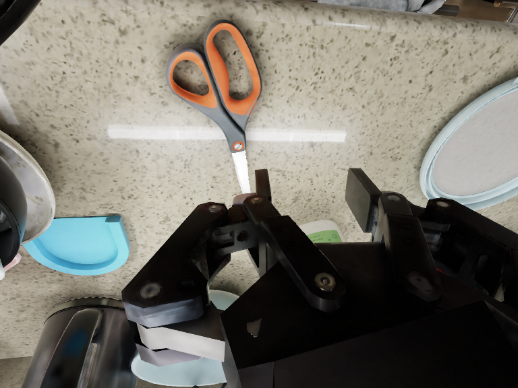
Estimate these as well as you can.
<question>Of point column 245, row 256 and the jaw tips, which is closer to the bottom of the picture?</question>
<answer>Point column 245, row 256.</answer>
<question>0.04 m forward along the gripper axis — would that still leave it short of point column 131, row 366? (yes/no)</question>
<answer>Yes.</answer>
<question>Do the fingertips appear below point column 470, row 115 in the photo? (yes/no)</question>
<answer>Yes.</answer>
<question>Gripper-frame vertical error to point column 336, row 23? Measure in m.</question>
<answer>Up by 0.089 m.</answer>
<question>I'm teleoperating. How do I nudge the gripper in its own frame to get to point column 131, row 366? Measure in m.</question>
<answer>Left by 0.205 m, down by 0.329 m and forward by 0.097 m.</answer>
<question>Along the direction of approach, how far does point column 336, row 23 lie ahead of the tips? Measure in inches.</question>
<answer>Roughly 4.4 in.</answer>
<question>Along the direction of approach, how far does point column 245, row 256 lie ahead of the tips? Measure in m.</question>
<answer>Roughly 0.183 m.</answer>
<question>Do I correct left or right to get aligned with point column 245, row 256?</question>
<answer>Left.</answer>
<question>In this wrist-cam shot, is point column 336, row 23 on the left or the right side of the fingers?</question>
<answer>Right.</answer>
